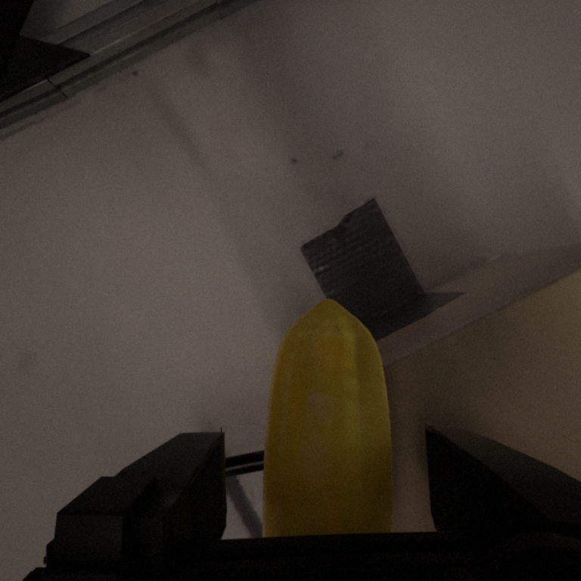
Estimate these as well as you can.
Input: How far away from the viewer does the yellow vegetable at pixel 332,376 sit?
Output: 89 millimetres
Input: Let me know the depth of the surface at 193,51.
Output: 224 millimetres
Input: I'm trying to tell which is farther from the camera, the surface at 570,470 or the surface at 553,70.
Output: the surface at 553,70
